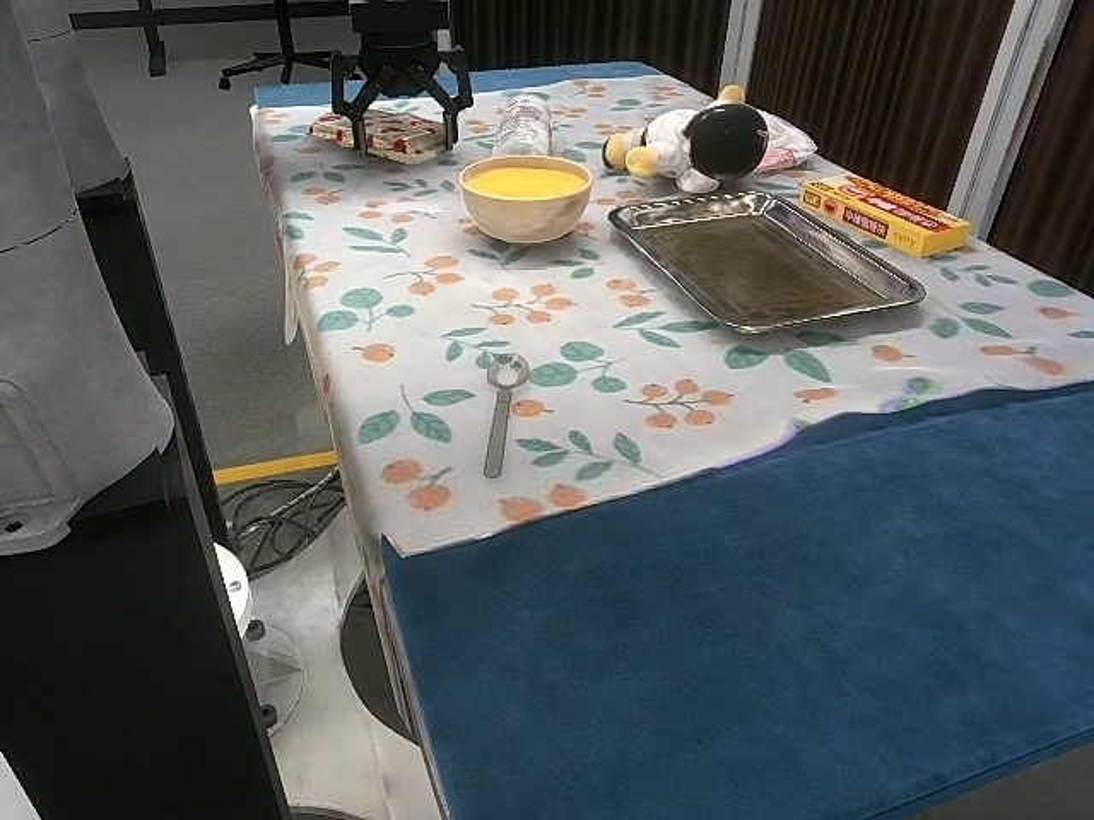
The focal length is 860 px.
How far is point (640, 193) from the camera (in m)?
0.876
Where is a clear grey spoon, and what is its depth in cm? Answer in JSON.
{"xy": [493, 369], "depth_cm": 58.4}
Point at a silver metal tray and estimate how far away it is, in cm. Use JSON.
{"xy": [783, 274], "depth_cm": 71.6}
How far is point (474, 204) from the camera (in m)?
0.724
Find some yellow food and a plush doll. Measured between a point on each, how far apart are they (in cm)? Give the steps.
Yellow food: at (508, 175), depth ≈ 78.4 cm
Plush doll: at (677, 137), depth ≈ 85.6 cm
Difference across the image ≈ 17.5 cm
Depth difference = 85.6 - 78.4 = 7.2 cm
Straight-line distance = √(difference across the image² + depth difference²) = √(17.5² + 7.2²) = 18.9 cm
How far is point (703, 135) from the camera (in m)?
0.835
